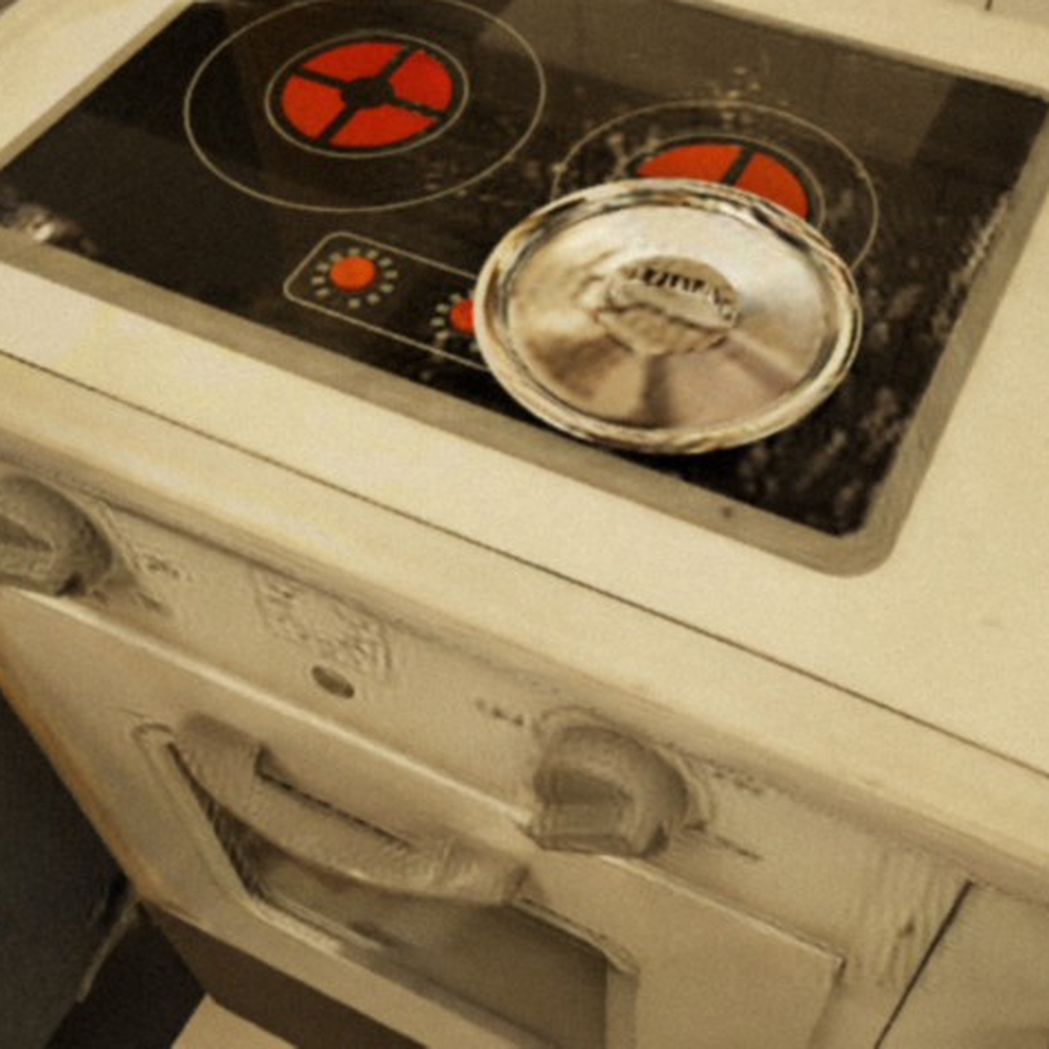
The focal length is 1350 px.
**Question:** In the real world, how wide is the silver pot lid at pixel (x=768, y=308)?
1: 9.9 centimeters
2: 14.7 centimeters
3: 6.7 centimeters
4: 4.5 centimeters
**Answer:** 1

